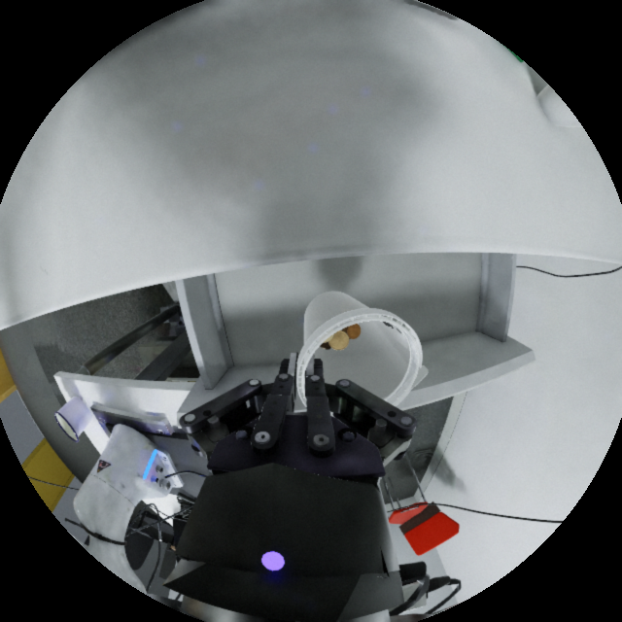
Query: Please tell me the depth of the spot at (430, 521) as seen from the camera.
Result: 90.2 centimetres.
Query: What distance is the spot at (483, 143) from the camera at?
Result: 10.6 centimetres.
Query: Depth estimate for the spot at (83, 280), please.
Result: 11.8 centimetres.
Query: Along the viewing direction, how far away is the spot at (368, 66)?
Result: 8.8 centimetres.
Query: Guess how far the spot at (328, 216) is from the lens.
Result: 12.2 centimetres.
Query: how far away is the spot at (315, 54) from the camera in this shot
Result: 8.4 centimetres.
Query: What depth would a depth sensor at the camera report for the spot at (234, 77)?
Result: 8.7 centimetres.
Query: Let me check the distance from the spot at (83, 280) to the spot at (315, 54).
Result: 24.7 centimetres.
